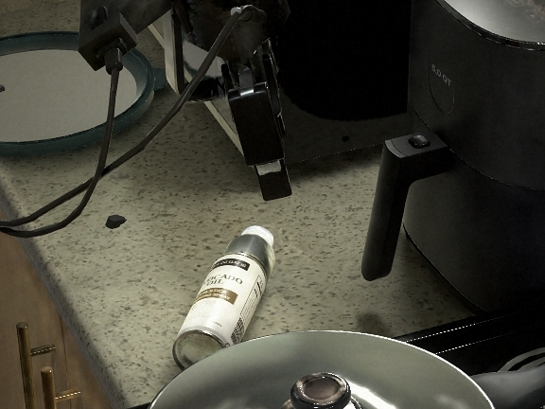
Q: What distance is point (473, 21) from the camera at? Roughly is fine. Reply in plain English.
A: Depth: 1.9 meters.
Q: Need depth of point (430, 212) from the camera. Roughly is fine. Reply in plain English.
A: Looks like 2.0 meters.
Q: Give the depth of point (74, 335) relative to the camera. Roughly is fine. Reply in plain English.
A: The depth is 2.0 meters.
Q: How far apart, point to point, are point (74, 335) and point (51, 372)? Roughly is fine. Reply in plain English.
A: Just about 0.2 meters.
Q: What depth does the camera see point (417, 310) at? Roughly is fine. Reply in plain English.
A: 2.0 meters, roughly.
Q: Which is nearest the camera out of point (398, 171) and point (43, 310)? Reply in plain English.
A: Point (398, 171) sits closer.
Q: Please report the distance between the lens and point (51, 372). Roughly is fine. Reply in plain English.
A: Roughly 2.2 meters from the viewpoint.
